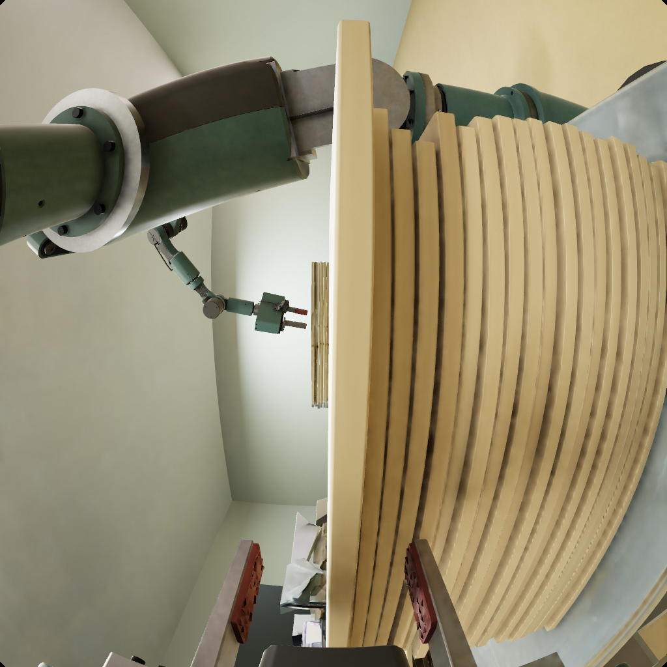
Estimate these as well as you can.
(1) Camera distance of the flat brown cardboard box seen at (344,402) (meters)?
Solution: 0.075 meters
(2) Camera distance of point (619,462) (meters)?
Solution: 0.126 meters
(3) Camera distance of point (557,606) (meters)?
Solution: 0.150 meters
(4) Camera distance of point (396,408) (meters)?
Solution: 0.134 meters
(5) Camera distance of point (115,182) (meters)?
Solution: 0.214 meters
